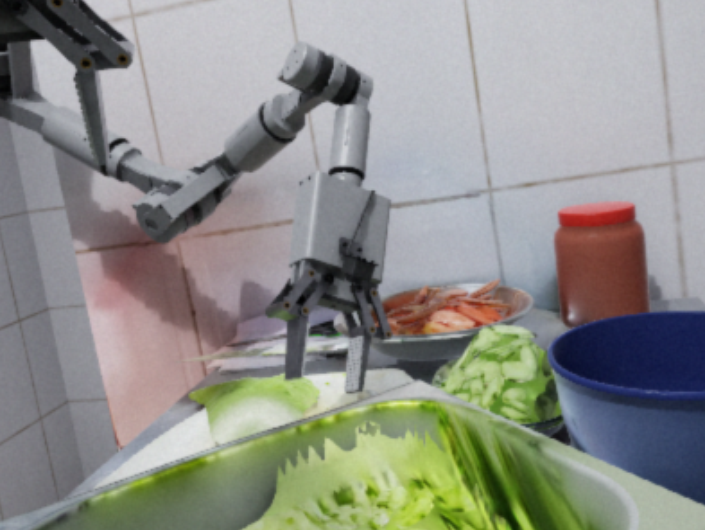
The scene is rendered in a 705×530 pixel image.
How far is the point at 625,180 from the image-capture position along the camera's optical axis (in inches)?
39.79

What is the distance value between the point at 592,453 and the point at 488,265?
1.839 ft

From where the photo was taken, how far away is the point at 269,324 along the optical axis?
1.149 metres

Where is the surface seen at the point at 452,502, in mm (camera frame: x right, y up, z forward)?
(68, -161, 492)

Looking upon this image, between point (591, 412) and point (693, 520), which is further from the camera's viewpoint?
point (591, 412)

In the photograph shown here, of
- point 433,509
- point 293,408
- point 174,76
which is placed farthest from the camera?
point 174,76

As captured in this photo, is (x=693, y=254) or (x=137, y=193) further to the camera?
(x=137, y=193)

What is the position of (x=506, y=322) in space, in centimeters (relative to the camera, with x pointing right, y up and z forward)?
(18.4, -6.8, 85.4)

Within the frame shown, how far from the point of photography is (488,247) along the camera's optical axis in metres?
1.069

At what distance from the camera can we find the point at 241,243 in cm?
114.6

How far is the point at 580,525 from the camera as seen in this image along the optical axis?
0.406 meters

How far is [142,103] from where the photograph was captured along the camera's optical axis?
1.131 meters

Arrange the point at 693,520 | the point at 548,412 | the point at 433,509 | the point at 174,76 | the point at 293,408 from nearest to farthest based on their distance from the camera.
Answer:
the point at 693,520, the point at 433,509, the point at 548,412, the point at 293,408, the point at 174,76

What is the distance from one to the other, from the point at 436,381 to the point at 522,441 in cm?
30.9

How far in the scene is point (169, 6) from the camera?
42.86 inches

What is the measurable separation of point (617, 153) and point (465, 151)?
0.214 metres

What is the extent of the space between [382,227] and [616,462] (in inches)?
13.19

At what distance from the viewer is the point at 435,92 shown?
1037mm

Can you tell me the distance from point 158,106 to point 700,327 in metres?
0.847

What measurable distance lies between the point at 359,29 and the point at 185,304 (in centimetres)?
52.1

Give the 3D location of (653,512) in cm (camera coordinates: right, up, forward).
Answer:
(14.7, -12.0, 35.1)

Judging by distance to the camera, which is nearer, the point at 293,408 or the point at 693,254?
the point at 293,408

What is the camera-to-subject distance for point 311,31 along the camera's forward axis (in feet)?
3.458
